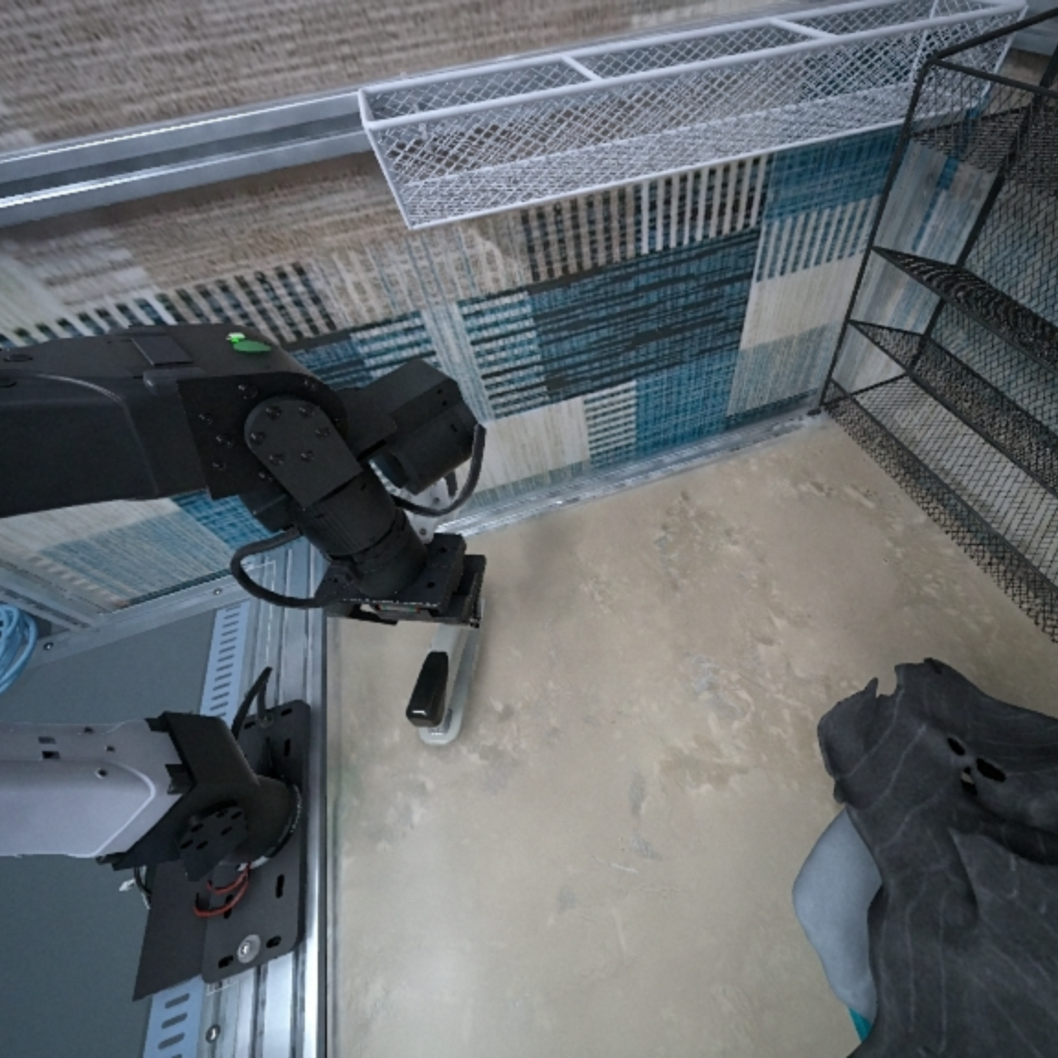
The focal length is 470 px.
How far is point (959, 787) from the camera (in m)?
0.263
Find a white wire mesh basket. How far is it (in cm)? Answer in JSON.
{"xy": [410, 120], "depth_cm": 25.0}
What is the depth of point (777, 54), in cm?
28.1
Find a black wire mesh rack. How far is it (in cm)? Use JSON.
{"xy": [1038, 101], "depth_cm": 34.7}
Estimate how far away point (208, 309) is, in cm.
38.6
